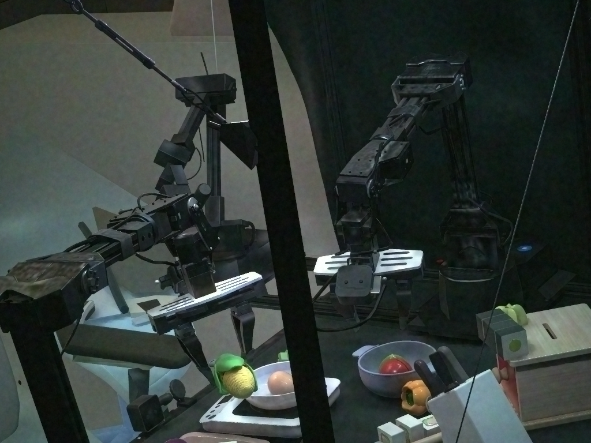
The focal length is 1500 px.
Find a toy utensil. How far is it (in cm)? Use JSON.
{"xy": [437, 366], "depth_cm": 194.0}
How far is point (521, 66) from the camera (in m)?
2.534
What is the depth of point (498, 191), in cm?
256.2
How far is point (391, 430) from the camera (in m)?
2.060
